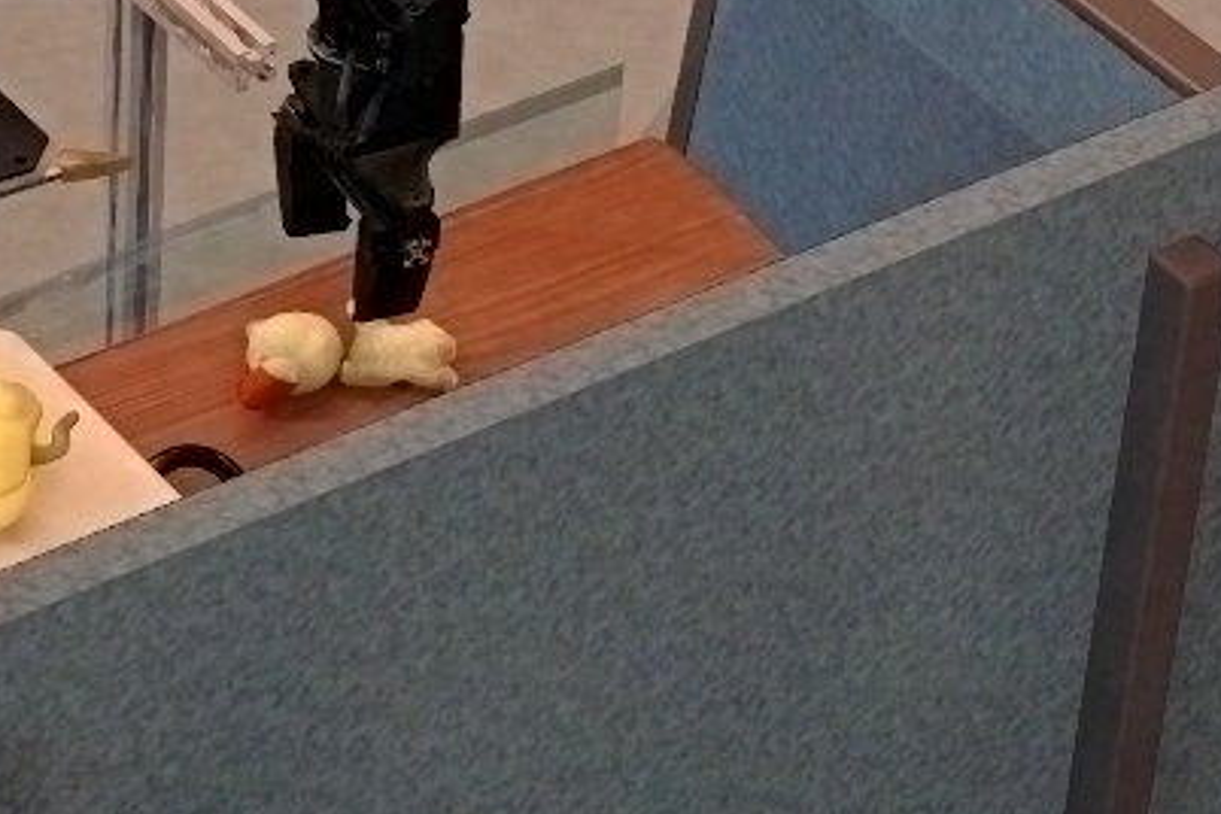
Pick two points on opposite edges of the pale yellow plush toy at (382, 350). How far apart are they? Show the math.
Real size ≈ 7.8 cm
Edges: (249, 363), (455, 343)
Size in pixels = √((455 - 249)² + (363 - 343)²) = 207 px
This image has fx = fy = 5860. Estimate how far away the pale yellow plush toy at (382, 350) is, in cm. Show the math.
Depth = focal length · real size / size in pixels = 5860 · 7.8 / 207 = 220.8 cm
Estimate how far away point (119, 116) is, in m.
2.533
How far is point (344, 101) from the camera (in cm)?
209.0
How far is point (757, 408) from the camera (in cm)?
183.8
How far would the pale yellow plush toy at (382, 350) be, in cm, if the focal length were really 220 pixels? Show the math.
Depth = focal length · real size / size in pixels = 220 · 7.8 / 207 = 8.3 cm
